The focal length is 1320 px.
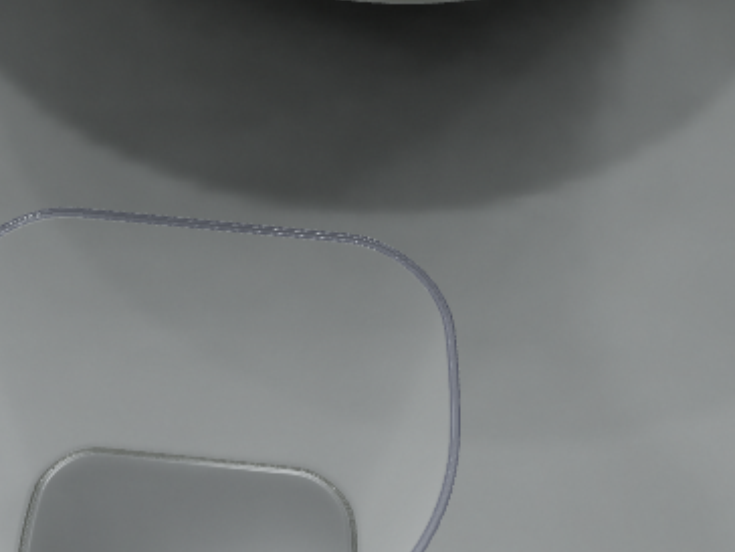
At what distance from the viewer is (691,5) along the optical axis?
12.38 inches

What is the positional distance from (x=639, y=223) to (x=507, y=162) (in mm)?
30

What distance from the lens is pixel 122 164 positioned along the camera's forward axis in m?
0.276

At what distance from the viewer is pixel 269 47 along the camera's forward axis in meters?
0.295

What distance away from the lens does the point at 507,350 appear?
0.874ft

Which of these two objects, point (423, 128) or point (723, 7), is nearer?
point (423, 128)

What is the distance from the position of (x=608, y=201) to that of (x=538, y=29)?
0.152 feet

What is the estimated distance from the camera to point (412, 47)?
0.300m

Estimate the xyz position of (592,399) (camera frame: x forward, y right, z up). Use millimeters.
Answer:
(264, 44, -24)

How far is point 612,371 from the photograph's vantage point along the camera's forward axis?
0.877ft

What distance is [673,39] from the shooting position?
309 millimetres

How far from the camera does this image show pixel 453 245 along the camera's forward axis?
276mm

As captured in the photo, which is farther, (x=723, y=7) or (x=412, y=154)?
(x=723, y=7)

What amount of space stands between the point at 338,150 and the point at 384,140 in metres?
0.010

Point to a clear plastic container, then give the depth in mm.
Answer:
(162, 544), 235 mm

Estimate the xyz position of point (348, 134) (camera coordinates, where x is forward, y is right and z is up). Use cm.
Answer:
(28.6, -0.4, 3.0)

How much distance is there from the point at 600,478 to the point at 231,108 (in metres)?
0.109
